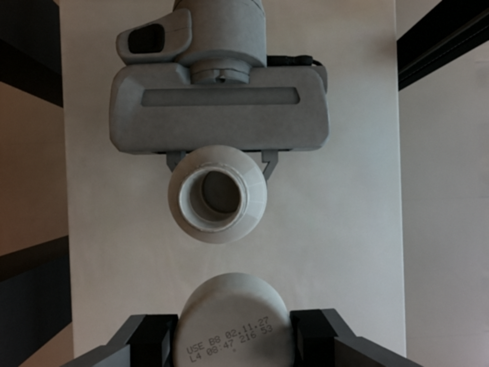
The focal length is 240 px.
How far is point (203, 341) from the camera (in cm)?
7.2
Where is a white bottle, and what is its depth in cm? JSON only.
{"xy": [226, 204], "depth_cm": 29.7}
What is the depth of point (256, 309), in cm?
7.2
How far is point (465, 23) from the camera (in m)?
0.24
